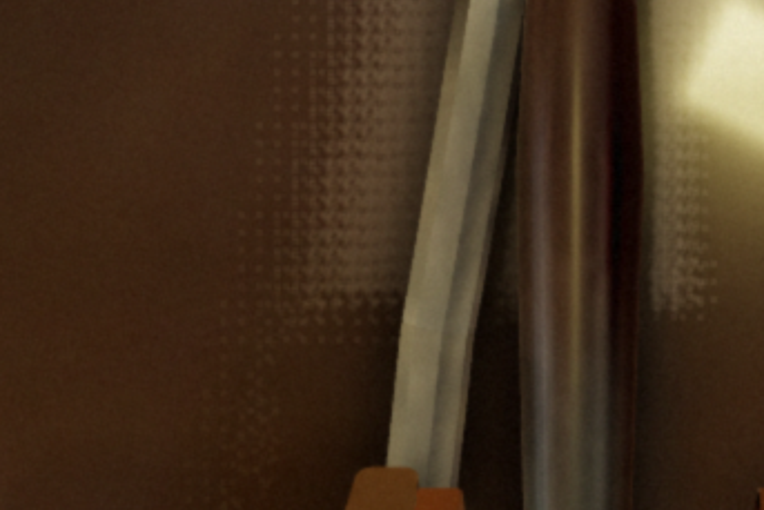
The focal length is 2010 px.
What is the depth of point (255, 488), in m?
0.182
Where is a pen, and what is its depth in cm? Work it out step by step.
Location: (564, 312)
Endpoints: (517, 207), (643, 207)
Apparent span = 643 − 517 = 126 px
Actual span ≈ 1.0 cm
Distance from the camera = focal length × actual span / apparent span = 2010 × 1.0 / 126 = 16.0 cm
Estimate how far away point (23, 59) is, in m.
0.174
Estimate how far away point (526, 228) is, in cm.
16.4
